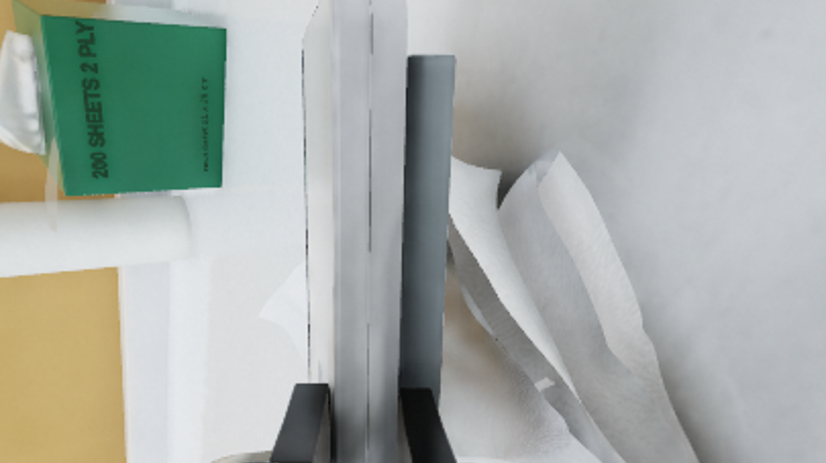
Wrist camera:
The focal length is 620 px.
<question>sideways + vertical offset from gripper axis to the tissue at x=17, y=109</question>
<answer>Left 9.0 inches and up 3.2 inches.</answer>
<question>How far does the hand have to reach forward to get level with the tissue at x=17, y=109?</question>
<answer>12.4 inches.</answer>
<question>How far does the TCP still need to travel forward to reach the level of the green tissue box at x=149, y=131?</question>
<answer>13.0 inches.</answer>
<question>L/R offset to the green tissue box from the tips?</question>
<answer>Left 5.8 inches.</answer>
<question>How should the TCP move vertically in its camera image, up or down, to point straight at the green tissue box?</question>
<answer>Up.</answer>
